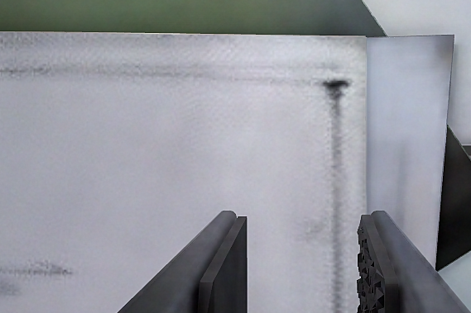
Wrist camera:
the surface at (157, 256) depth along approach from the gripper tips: 27 mm
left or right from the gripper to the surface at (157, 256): Left
